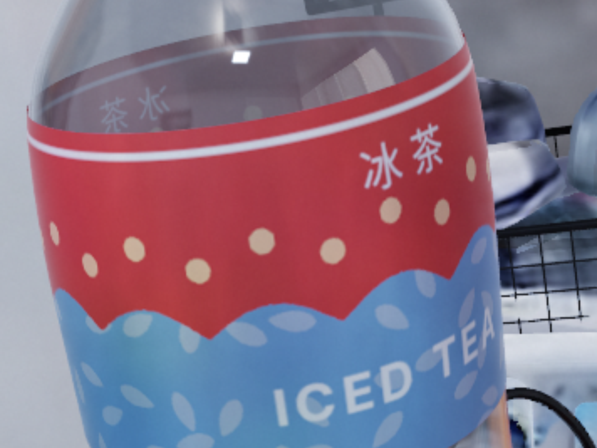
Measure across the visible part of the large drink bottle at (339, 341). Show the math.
Physical span ≈ 10.4 cm
Endpoints: (68, 365), (502, 327)
Span in the image = sqrt((502 - 68)^2 + (365 - 327)^2) = 436 px
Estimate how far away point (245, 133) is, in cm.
26.8
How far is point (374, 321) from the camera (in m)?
0.284
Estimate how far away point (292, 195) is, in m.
0.271
